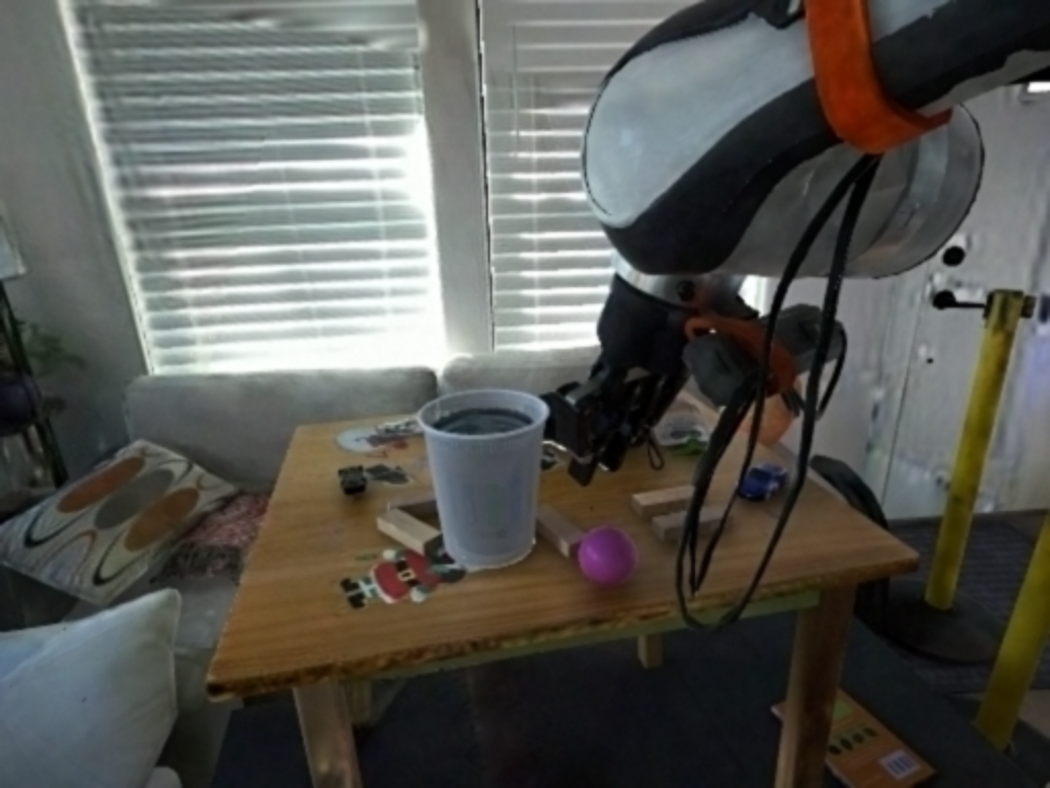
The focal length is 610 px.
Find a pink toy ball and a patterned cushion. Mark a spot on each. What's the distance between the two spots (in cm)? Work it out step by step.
Pink toy ball: pixel (603, 548), depth ≈ 50.6 cm
Patterned cushion: pixel (111, 528), depth ≈ 135.8 cm
Offset in the image plane ≈ 100.2 cm
Depth offset = 135.8 - 50.6 = 85.2 cm
Total distance = sqrt(offset in the image plane^2 + depth offset^2) = sqrt(100.2^2 + 85.2^2) = 131.5 cm
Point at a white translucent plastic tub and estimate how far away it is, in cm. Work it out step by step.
Location: (491, 522)
Opposite edges: (482, 389), (482, 568)
Span in pixels = 568 - 389 = 179 px
True span ≈ 16.9 cm
Distance = focal length * true span / span in pixels = 610 * 16.9 / 179 = 57.6 cm
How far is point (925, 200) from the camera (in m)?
0.25
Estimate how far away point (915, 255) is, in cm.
28.0
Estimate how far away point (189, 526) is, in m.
1.53
